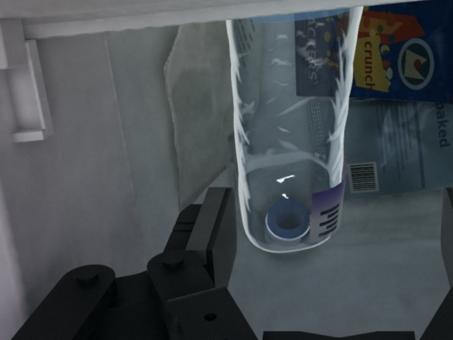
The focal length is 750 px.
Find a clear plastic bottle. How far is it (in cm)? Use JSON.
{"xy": [274, 93], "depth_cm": 32.5}
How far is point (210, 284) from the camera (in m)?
0.166
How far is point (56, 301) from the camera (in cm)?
16.0
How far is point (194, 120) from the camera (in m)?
0.377
